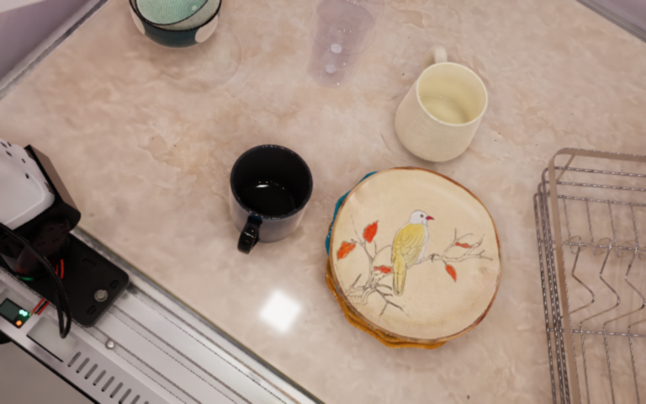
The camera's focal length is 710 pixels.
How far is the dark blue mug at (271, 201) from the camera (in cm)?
81.8
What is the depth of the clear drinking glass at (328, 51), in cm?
87.2
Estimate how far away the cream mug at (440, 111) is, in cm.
86.5
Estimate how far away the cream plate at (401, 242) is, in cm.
79.1
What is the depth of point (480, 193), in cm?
90.0
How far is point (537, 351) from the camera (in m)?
0.83
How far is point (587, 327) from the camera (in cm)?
84.8
